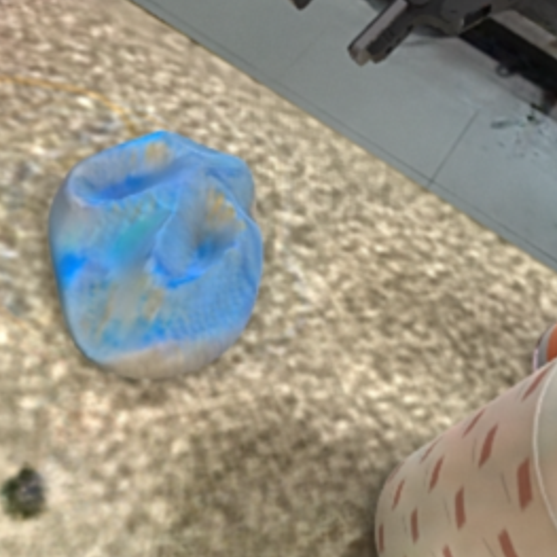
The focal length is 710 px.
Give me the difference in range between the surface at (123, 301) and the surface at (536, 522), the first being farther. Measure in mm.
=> 158 millimeters.
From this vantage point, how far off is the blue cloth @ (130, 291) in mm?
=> 336 millimeters.
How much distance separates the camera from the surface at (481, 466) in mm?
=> 213 millimeters.
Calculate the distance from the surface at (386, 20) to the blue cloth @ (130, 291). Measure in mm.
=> 181 millimeters.
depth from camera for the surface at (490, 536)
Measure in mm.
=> 210 millimeters.
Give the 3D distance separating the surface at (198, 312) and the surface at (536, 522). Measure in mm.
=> 191 millimeters.
